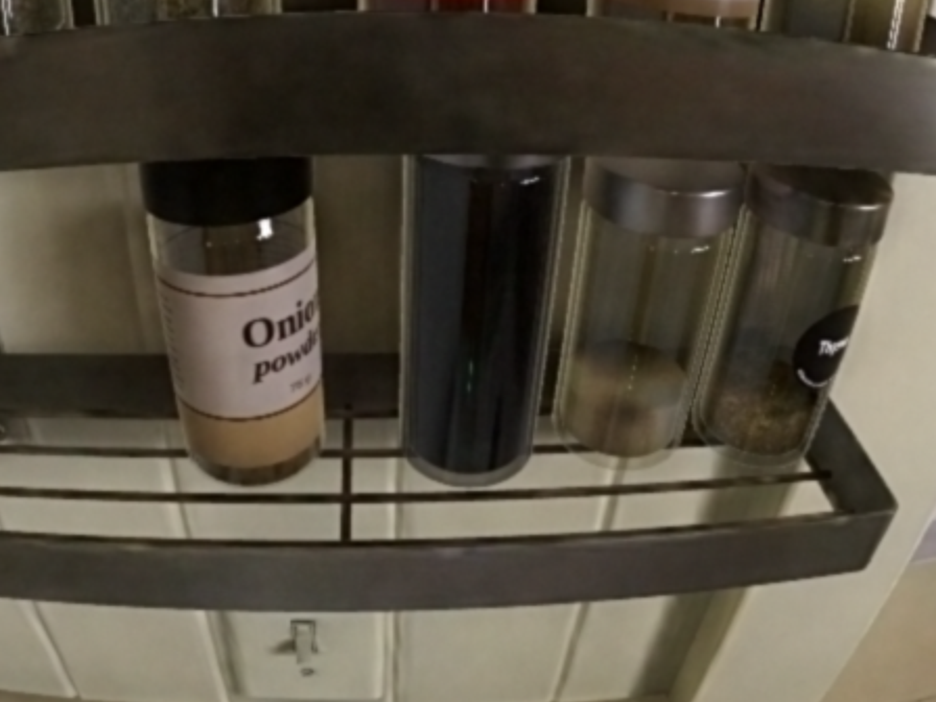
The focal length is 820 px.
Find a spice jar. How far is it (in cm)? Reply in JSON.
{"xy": [646, 278], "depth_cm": 20.2}
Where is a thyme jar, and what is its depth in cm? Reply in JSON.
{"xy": [790, 341], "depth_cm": 21.2}
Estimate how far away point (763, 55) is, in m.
0.128
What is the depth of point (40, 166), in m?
0.134
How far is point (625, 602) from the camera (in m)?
0.345
